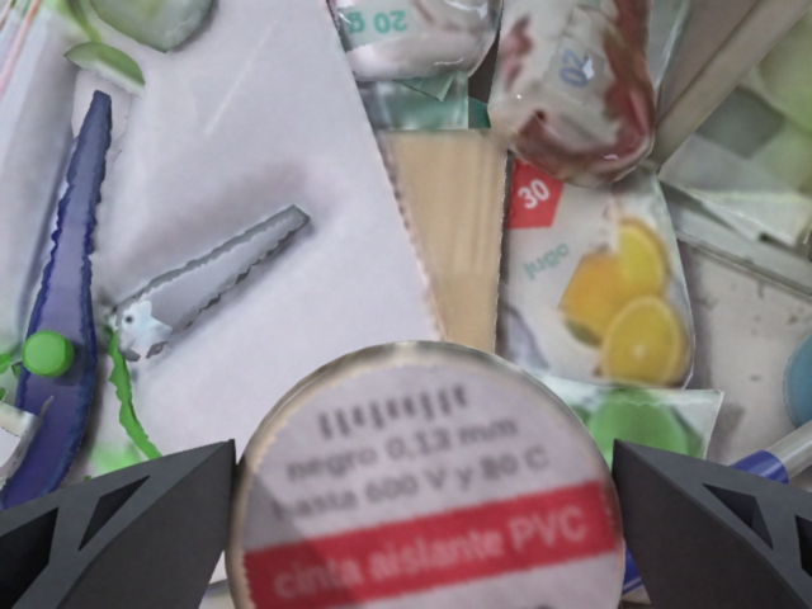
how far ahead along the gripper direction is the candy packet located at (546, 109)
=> 14.0 cm.
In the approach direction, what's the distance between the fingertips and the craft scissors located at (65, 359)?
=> Approximately 12.0 cm.
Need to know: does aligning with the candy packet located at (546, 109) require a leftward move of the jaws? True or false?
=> false
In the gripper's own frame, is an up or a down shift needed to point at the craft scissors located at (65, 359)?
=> Shift down.
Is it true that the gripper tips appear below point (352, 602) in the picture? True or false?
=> False.
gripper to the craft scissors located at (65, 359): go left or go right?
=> Hmm, left.
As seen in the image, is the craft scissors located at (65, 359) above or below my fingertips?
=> The craft scissors located at (65, 359) appears above the fingertips in the image.
